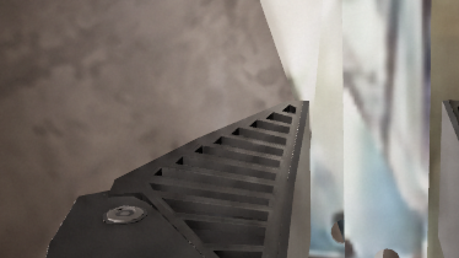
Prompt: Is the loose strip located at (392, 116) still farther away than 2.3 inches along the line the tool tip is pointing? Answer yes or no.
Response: no

